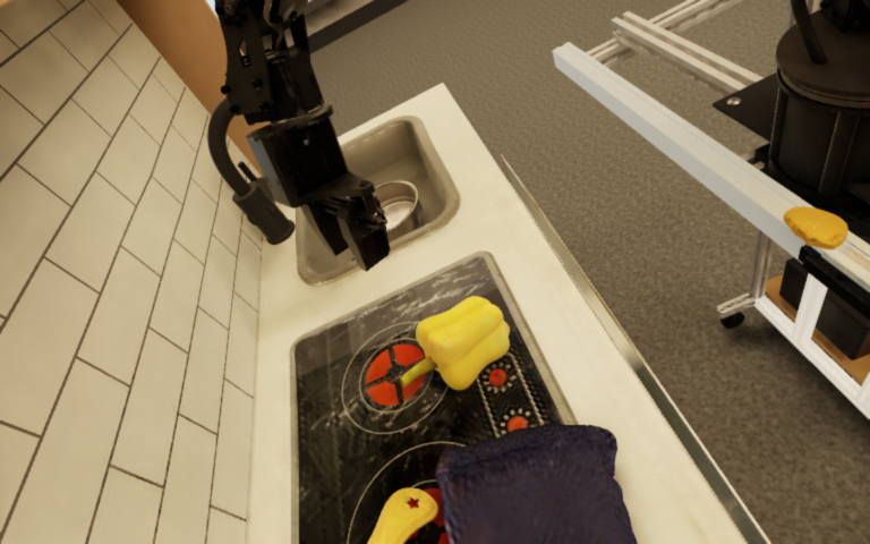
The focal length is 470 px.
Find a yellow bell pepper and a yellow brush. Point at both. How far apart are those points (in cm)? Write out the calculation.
Yellow bell pepper: at (471, 333), depth ≈ 29.7 cm
Yellow brush: at (398, 509), depth ≈ 27.9 cm
Offset in the image plane ≈ 11.2 cm
Depth offset = 29.7 - 27.9 = 1.8 cm
Total distance = √(offset in the image plane² + depth offset²) = √(11.2² + 1.8²) = 11.3 cm
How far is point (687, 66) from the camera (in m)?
0.407
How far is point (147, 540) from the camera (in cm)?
25.0
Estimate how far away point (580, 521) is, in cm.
22.4
